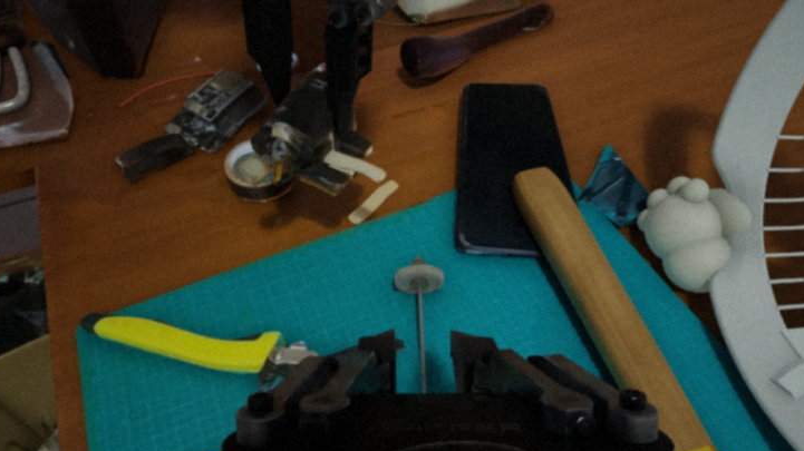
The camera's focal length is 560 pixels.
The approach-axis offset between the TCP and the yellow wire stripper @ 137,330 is 5.3 cm.
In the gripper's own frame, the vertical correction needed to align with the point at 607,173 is 6.7 cm up.
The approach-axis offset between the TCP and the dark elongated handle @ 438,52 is 19.6 cm.
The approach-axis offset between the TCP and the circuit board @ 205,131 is 16.9 cm.
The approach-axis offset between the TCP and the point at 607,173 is 14.1 cm.
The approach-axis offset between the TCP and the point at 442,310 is 7.3 cm.
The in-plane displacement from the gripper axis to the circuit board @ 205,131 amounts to 14.1 cm left and 9.5 cm up.
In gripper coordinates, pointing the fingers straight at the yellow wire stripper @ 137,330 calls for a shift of 14.1 cm left and 1.2 cm down.
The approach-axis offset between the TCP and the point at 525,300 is 7.7 cm.
